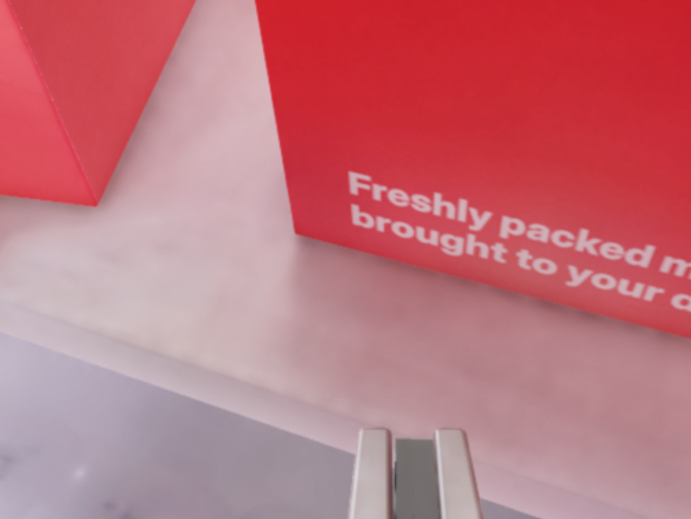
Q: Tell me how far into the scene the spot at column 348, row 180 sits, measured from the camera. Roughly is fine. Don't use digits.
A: Fourteen inches
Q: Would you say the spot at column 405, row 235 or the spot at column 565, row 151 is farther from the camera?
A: The spot at column 405, row 235
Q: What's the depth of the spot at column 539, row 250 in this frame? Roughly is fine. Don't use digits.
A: Fourteen inches
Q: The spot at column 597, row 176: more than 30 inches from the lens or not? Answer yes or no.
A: No
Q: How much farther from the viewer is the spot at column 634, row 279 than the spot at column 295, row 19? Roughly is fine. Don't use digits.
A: Two inches
